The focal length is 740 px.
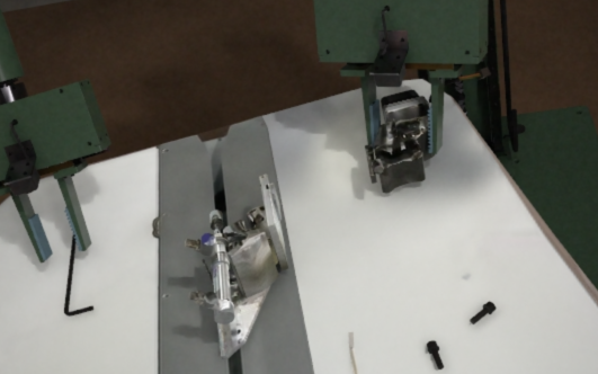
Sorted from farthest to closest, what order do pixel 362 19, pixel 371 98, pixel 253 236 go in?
pixel 371 98 → pixel 362 19 → pixel 253 236

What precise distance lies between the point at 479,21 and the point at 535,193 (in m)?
0.83

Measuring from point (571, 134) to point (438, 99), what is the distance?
2.952 feet

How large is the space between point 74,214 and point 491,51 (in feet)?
2.70

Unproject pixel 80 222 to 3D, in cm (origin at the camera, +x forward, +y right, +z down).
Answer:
(75.2, -22.3, 3.6)

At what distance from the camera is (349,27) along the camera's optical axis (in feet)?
2.29

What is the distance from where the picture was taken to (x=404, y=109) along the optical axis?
0.73 metres

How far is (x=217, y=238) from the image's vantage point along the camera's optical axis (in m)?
0.65

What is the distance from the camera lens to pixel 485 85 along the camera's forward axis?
1.38 m

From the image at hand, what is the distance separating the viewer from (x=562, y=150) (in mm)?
1476

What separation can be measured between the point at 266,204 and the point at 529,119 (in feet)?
3.42

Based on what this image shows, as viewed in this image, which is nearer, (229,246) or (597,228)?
(229,246)

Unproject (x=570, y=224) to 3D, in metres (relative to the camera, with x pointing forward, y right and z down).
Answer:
(1.337, 0.483, 0.067)

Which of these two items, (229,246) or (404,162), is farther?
(404,162)

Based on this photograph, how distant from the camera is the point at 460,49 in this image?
26.15 inches

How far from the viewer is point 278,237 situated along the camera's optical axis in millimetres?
660

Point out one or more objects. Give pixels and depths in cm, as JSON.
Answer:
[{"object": "silver bracket", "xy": [251, 277], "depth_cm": 65.9}]

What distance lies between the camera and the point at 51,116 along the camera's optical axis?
0.71 meters
